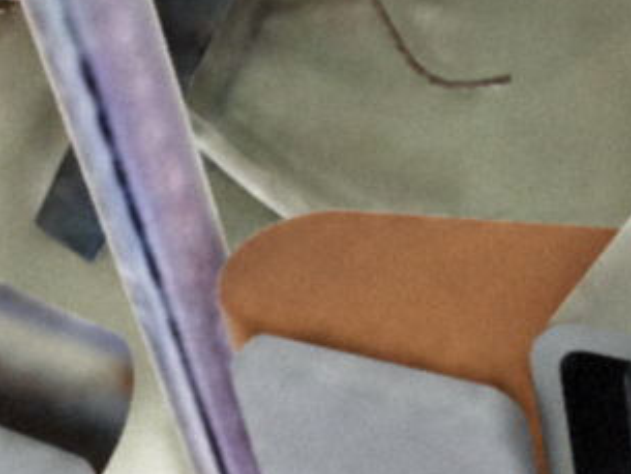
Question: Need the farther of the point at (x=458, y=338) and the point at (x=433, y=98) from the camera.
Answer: the point at (x=433, y=98)

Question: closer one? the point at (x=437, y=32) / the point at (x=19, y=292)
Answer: the point at (x=19, y=292)

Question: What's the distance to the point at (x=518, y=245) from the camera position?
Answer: 105mm

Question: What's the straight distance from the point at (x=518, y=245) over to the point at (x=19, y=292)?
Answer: 38mm

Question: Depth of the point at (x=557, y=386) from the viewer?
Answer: 90mm

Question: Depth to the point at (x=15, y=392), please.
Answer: 100mm

